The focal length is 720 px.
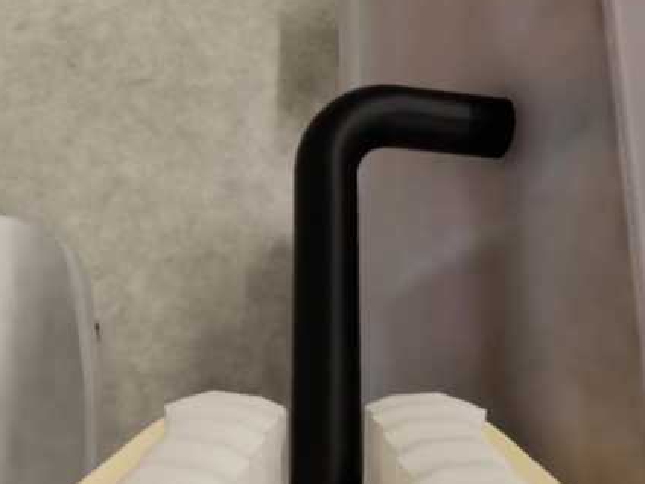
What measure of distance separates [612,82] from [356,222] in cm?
3.9

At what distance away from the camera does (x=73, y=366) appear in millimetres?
575

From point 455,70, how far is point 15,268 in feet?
1.526

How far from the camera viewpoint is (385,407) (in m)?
0.097

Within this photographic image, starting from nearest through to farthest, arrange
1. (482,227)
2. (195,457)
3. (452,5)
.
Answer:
(195,457), (482,227), (452,5)

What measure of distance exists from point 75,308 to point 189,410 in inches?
22.67

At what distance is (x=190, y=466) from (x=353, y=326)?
0.108 feet

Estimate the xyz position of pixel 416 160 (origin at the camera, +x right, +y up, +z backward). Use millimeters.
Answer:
(21, 18, -161)

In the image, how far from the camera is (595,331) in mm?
90

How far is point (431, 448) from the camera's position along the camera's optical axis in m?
0.079

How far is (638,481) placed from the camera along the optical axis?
0.260 feet

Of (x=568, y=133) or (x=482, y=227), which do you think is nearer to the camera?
(x=568, y=133)

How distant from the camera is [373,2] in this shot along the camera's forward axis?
206 millimetres

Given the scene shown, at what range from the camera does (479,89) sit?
130 mm

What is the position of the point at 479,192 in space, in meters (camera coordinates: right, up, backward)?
(0.028, 0.009, -0.127)

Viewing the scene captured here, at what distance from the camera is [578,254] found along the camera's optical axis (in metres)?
0.095

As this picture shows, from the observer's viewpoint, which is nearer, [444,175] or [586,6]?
[586,6]

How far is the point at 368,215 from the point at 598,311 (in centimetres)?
10.9

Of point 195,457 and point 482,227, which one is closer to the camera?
point 195,457

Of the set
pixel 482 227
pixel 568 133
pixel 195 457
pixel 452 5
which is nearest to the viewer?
pixel 195 457

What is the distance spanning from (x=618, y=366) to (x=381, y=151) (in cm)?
11.2

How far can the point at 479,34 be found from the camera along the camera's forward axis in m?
0.132

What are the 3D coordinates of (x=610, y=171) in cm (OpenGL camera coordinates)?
(3.6, 0.9, -8.9)
